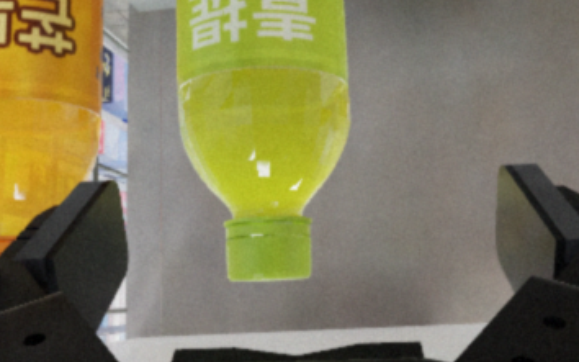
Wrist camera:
Prompt: Depth of the lime green bottle at (x=295, y=46) from the viewer? A rough figure will do. Reply in plain English.
Response: Estimated at 24 cm.

Prompt: is pixel (x=429, y=54) closer than 30 cm to the camera
Reply YES or NO.
Response: NO

Prompt: Tell me the distance from the viewpoint to pixel (x=578, y=282). A rough figure will do. Reply in plain English.
Response: Depth: 10 cm.

